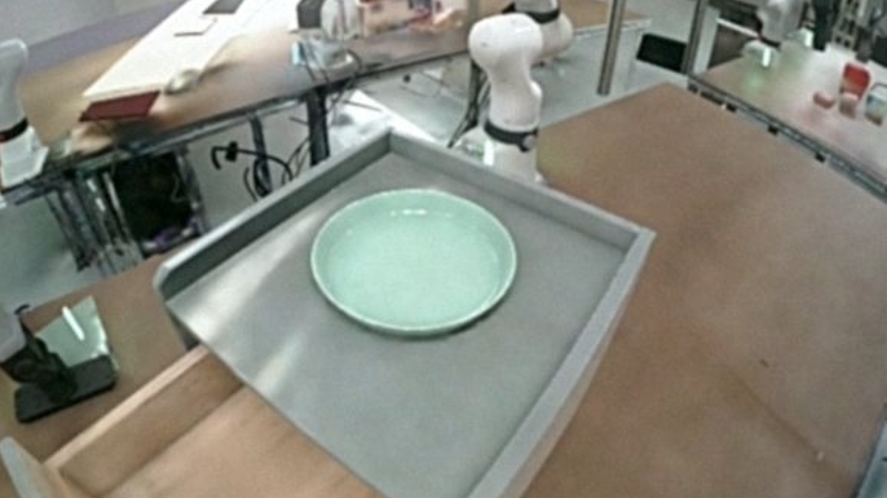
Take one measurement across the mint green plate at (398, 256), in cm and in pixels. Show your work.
True size ≈ 18.5 cm
Edges: (311, 262), (515, 262)
Size in the image = 515 − 311 = 204 px
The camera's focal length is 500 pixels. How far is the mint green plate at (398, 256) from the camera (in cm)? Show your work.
Depth = focal length × true size ÷ size in the image = 500 × 18.5 ÷ 204 = 45.3 cm
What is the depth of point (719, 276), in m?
0.88
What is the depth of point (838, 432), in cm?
56.1
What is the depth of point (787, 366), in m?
0.69
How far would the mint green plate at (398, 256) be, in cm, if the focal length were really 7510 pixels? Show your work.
Depth = focal length × true size ÷ size in the image = 7510 × 18.5 ÷ 204 = 681.1 cm
